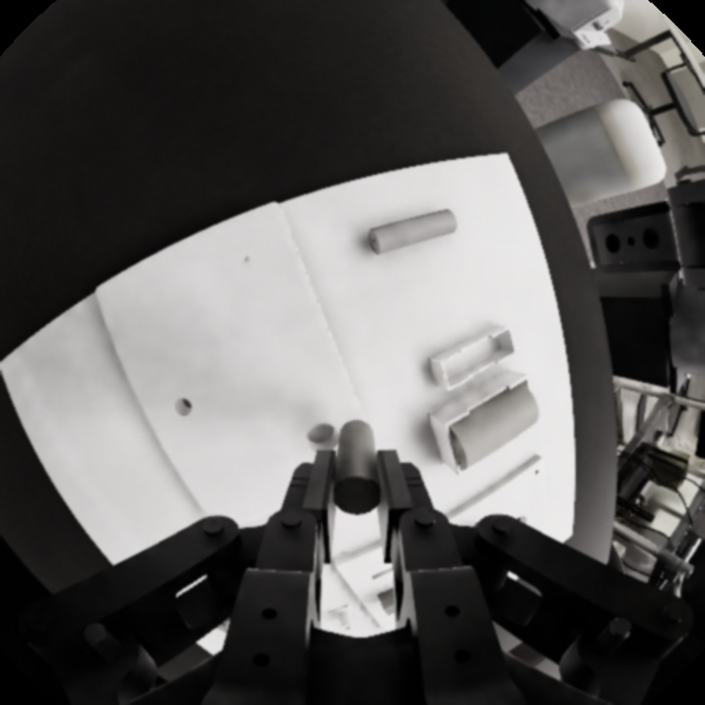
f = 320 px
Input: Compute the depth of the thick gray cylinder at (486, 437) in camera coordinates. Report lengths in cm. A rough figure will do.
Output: 16
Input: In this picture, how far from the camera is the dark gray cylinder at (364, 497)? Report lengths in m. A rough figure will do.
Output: 0.09
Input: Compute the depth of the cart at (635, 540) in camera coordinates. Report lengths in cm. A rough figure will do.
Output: 52
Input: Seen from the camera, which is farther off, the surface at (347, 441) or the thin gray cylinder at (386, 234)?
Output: thin gray cylinder at (386, 234)
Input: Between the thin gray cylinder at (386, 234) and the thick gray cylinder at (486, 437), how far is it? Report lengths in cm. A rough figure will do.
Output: 12
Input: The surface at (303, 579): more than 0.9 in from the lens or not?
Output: Yes.
